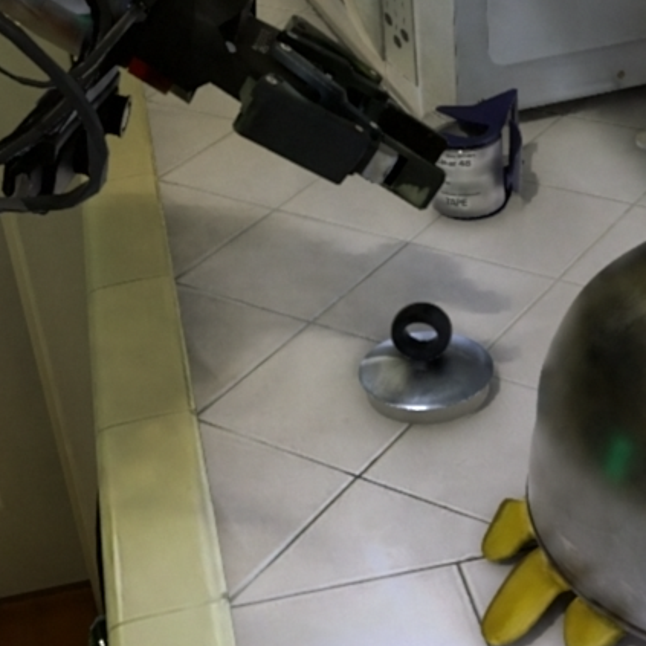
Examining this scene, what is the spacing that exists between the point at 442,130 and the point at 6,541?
1.201 metres

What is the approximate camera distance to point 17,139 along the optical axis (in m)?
0.631

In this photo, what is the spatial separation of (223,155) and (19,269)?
0.683 m

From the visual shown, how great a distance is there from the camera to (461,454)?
750mm

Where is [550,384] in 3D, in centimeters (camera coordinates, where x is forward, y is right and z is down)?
(62.7, 9.9, 2.7)

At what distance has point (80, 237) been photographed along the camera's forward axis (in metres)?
1.629

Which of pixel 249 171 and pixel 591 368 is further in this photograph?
pixel 249 171

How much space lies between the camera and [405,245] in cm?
94.2

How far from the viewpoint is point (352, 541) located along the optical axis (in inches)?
27.64

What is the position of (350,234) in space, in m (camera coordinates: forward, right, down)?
(0.961, 0.018, -0.059)

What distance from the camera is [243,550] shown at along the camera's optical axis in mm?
705

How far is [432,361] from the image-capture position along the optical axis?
784 millimetres

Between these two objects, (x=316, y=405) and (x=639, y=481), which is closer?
(x=639, y=481)

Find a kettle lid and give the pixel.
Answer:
[429, 359]

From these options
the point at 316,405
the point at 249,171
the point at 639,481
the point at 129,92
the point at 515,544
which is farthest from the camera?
the point at 129,92

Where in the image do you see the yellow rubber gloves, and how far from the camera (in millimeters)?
(509, 611), 638 millimeters

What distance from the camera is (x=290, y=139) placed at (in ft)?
2.153

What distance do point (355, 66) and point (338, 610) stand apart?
0.919 ft

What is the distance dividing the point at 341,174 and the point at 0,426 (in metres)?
1.297
